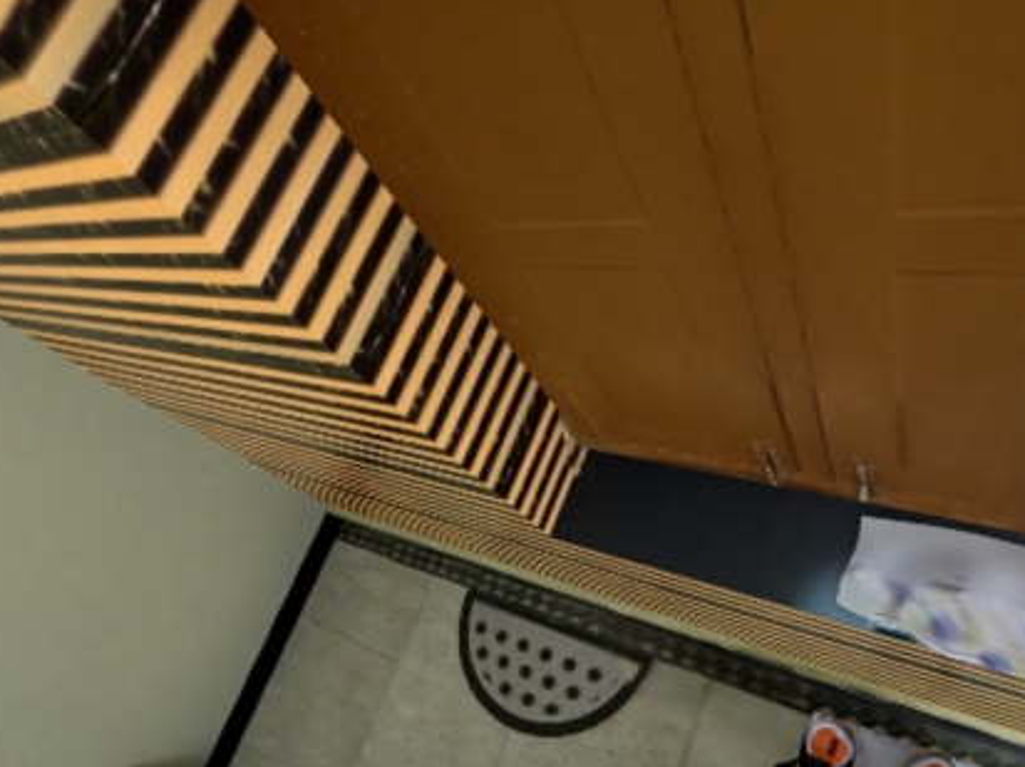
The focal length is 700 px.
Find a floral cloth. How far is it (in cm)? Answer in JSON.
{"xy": [989, 587], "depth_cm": 102.4}
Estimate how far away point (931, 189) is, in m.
0.57
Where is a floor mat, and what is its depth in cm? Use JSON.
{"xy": [549, 663], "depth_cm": 207.2}
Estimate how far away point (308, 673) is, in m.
2.54
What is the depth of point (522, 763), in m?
2.00
